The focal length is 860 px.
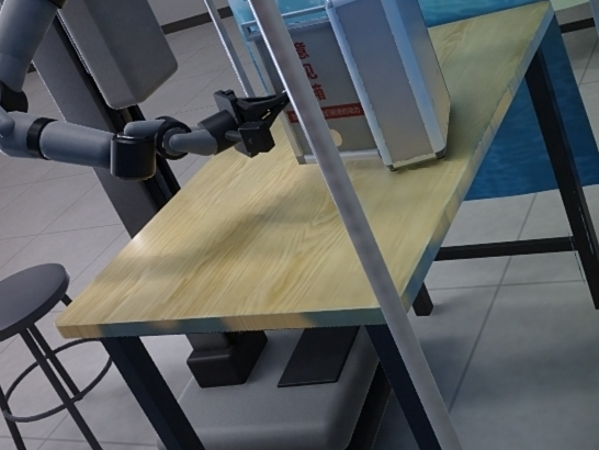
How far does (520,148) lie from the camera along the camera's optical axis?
6.372 feet

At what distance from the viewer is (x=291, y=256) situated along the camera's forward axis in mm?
1207

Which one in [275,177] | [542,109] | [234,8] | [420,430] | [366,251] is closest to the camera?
[366,251]

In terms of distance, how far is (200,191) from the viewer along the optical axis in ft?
5.114

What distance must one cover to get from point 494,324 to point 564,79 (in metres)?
0.644

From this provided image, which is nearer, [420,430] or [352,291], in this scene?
[352,291]

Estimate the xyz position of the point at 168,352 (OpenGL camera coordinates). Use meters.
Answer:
(-0.395, -0.386, -2.631)

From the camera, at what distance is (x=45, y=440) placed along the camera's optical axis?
248.5 centimetres

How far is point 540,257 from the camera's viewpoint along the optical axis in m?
2.282

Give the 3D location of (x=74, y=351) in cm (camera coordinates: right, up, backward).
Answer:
(-74.2, -41.7, -288.0)

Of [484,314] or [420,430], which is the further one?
[484,314]

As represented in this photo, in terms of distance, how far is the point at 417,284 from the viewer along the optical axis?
1051 millimetres

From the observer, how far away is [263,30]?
0.731m

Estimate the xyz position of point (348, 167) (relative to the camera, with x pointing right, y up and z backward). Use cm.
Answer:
(7.9, 9.4, -139.2)

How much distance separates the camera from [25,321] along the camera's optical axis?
6.947 feet

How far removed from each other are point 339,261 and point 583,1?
2212mm

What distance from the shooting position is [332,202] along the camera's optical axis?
1.302m

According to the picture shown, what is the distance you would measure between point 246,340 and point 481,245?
1.996 feet

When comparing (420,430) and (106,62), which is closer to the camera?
(420,430)

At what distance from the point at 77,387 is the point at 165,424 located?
1260 mm

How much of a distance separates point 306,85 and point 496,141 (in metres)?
1.281

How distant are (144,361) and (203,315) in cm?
26.2

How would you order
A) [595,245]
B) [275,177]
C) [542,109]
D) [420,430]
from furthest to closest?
[595,245]
[542,109]
[275,177]
[420,430]
